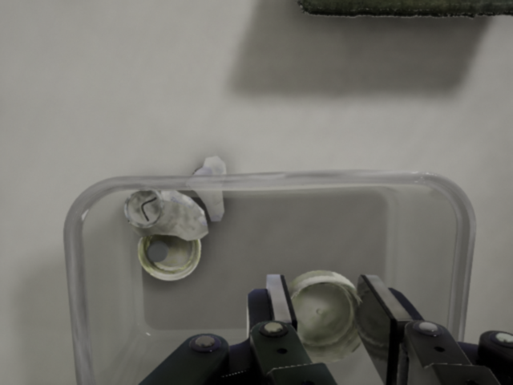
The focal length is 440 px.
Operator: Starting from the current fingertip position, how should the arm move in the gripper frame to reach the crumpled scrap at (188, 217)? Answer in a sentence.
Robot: The crumpled scrap at (188, 217) is 54 mm to the left, 14 mm up and 63 mm forward.
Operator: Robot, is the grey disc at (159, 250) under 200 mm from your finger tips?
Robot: Yes.
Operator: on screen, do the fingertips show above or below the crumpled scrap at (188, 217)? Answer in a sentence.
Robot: The fingertips appear below the crumpled scrap at (188, 217) in the 2D image.
